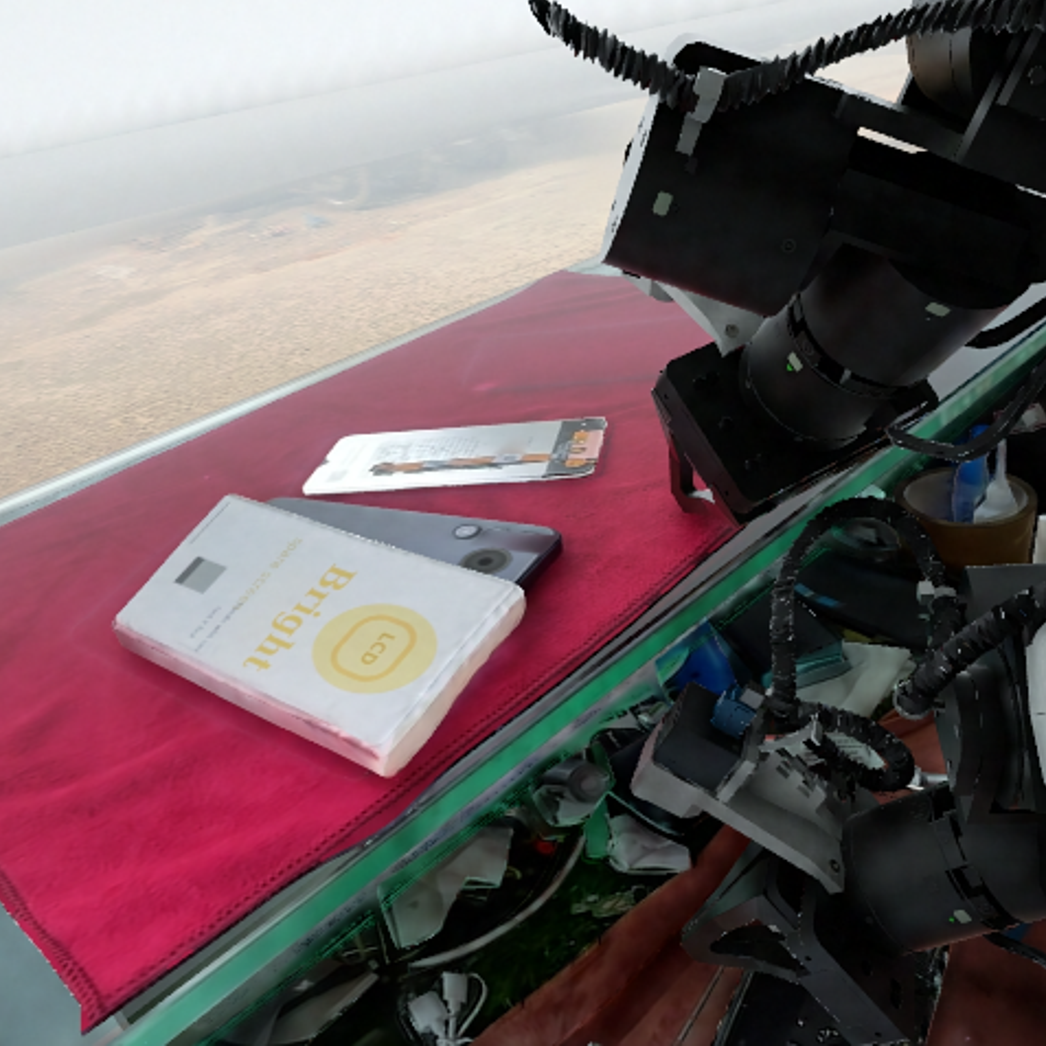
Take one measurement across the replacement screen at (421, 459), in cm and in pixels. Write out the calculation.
Real size ≈ 16.1 cm
Opposite edges: (318, 467), (600, 446)
Size in the image = √((600 - 318)² + (467 - 446)²) = 283 px
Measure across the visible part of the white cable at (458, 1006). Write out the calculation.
Real size ≈ 4.0 cm
Opposite edges: (421, 1037), (486, 985)
Size in the image = √((486 - 421)² + (1037 - 985)²) = 83 px
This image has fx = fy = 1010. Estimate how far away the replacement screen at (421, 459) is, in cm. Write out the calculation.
Distance from the camera = focal length · real size / size in the image = 1010 · 16.1 / 283 = 57.5 cm
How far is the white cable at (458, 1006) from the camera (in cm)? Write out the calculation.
Distance from the camera = focal length · real size / size in the image = 1010 · 4.0 / 83 = 48.7 cm
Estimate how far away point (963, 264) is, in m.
0.297
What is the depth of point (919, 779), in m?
0.569
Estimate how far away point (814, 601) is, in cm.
76.6
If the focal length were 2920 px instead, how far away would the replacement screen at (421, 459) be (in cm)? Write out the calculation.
Distance from the camera = focal length · real size / size in the image = 2920 · 16.1 / 283 = 166.1 cm
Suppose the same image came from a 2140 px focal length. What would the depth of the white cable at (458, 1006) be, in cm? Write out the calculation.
Distance from the camera = focal length · real size / size in the image = 2140 · 4.0 / 83 = 103.1 cm
